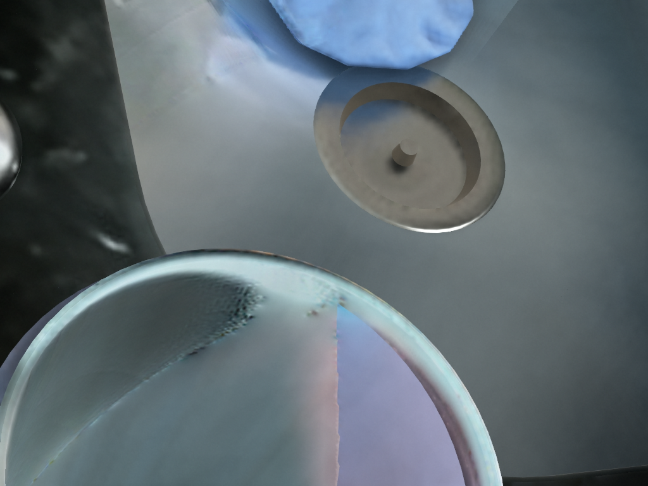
How much further from the camera does the spot at [497, 39] appear to be than the spot at [435, 421], in millimetres? Digits only. -> 418
How far does the camera sit from the spot at [121, 344], in millimetres? Digits only. -> 240
Find out if the spot at [595, 412] is farther than 410 mm from the camera
(yes/no) -> Yes.
Please determine whether the spot at [212, 429] is closer to the camera than the spot at [593, 392]. (yes/no) -> Yes.
The spot at [195, 227] — depth, in millimetres? Digits only. -> 550
Checking: how far is the spot at [195, 227] from the spot at [121, 344], in millimetres? Digits only. -> 311
The spot at [212, 429] to the spot at [435, 421], how far, in millimetres? Digits only. -> 55
